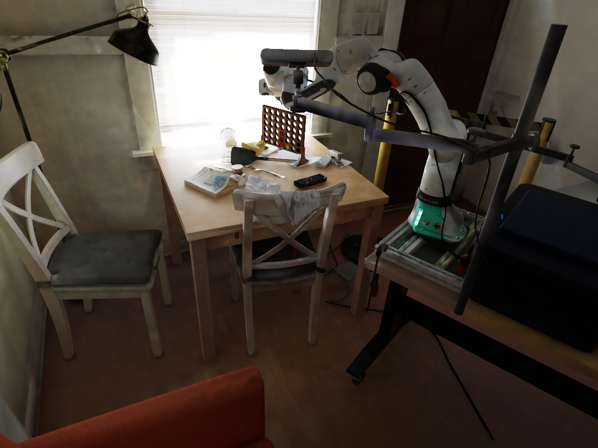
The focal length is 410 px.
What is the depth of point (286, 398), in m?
1.80
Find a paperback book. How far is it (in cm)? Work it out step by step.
Pixel: (201, 179)
Endpoints: (189, 177), (236, 188)
Apparent size = √((236 − 189)² + (188 − 177)²) = 48 px
True size ≈ 22.1 cm
Distance = focal length × true size / apparent size = 410 × 22.1 / 48 = 188.8 cm
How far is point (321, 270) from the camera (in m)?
1.81
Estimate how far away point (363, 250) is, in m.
2.02
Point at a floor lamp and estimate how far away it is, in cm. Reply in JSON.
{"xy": [128, 37], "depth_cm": 163.6}
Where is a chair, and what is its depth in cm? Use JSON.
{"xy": [123, 258], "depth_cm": 176.4}
